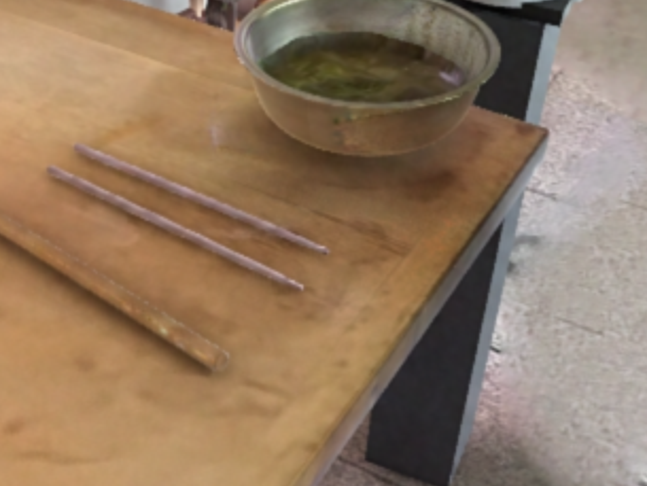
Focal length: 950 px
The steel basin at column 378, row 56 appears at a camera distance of 91 cm.
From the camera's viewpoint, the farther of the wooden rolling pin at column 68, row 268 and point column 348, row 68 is point column 348, row 68.
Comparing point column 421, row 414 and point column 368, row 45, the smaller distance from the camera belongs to point column 368, row 45.
